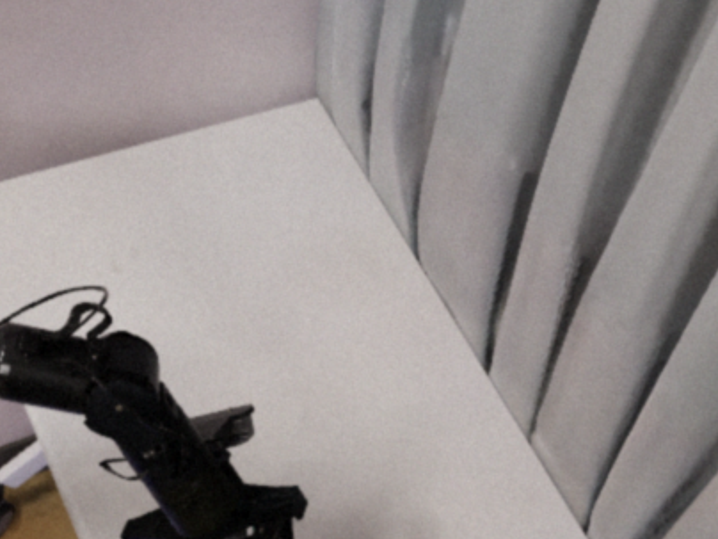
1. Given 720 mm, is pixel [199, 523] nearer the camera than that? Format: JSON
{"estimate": false}
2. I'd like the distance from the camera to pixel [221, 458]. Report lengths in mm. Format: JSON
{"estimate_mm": 1109}
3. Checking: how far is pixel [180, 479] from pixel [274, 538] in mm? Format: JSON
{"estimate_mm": 90}
